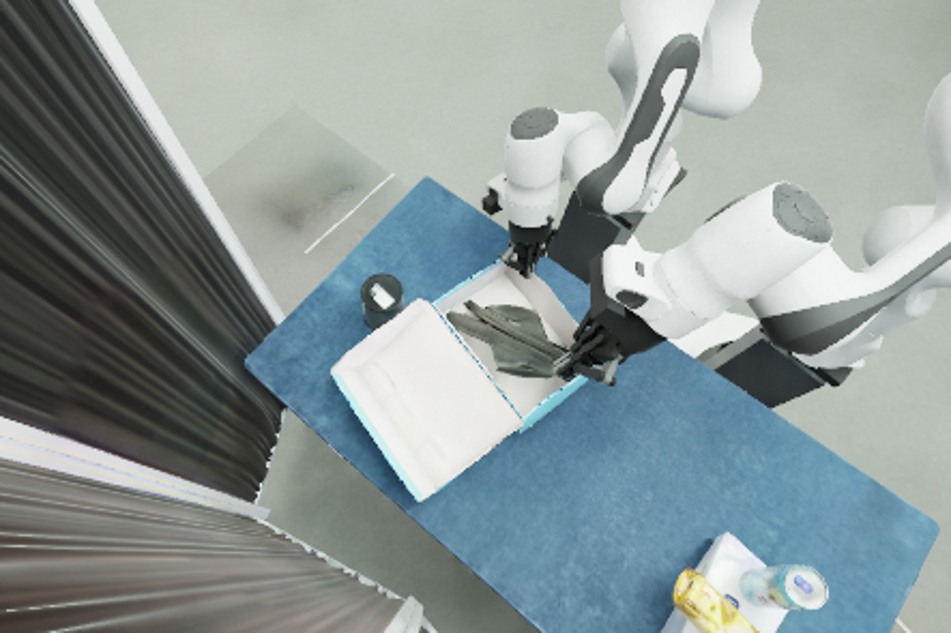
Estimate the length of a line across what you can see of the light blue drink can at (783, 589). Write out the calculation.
Actual span ≈ 6.2 cm
Edge pixels: (783, 564), (783, 608)
Span in pixels = 608 − 564 = 44 px
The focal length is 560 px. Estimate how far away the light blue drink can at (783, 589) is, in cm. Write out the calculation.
Depth = focal length × actual span ÷ span in pixels = 560 × 6.2 ÷ 44 = 78.9 cm
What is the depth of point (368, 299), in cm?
104.6
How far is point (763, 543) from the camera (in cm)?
98.6
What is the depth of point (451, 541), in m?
0.99
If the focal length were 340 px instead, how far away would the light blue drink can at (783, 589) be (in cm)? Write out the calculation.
Depth = focal length × actual span ÷ span in pixels = 340 × 6.2 ÷ 44 = 47.9 cm
